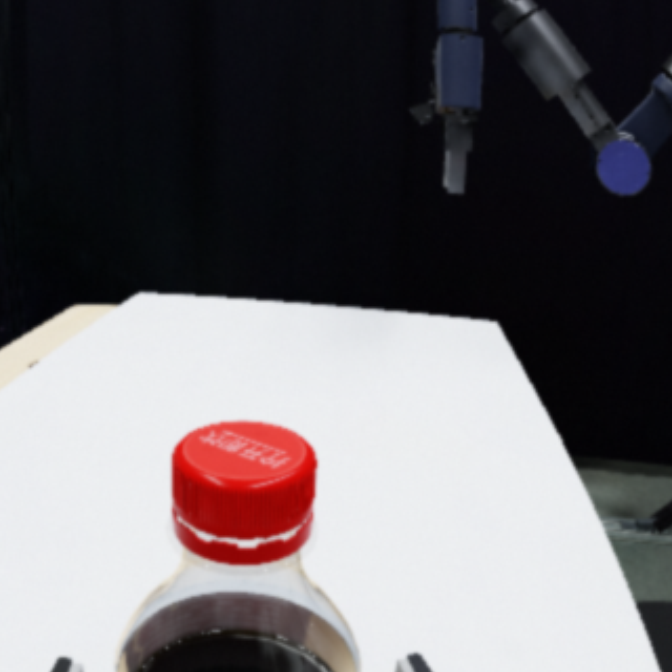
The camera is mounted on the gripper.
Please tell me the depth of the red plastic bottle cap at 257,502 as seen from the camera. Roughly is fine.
Maybe 5 inches.
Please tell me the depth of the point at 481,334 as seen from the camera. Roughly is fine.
Maybe 31 inches.
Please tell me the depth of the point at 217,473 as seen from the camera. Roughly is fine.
Maybe 5 inches.
